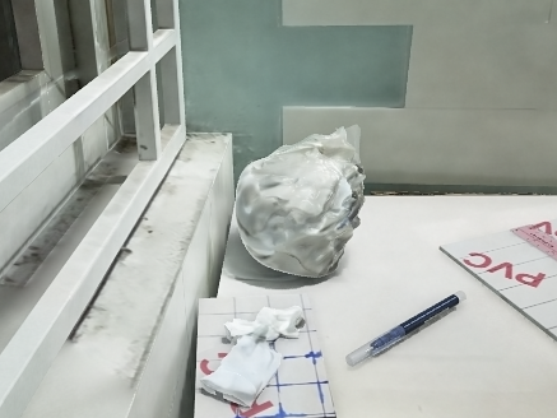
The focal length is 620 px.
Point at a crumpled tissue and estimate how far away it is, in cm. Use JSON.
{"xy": [287, 321], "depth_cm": 52.1}
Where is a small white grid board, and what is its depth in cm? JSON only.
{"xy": [300, 395], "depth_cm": 45.8}
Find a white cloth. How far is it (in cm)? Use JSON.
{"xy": [230, 384], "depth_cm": 45.7}
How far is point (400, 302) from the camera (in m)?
0.567
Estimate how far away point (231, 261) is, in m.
0.642
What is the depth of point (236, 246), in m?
0.670
